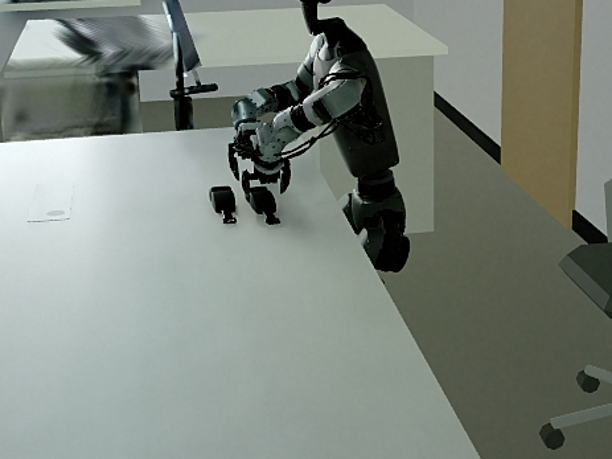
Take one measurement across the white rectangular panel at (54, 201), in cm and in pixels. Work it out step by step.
Real size ≈ 9.2 cm
Edge pixels: (31, 201), (71, 201)
Size in the image = 71 - 31 = 40 px
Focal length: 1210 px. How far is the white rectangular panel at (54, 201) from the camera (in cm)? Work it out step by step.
Distance from the camera = focal length * real size / size in the image = 1210 * 9.2 / 40 = 278.3 cm
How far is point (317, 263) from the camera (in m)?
2.360
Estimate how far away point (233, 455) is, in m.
1.651
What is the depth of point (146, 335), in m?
2.046
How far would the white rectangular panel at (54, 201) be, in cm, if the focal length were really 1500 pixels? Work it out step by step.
Distance from the camera = focal length * real size / size in the image = 1500 * 9.2 / 40 = 345.0 cm
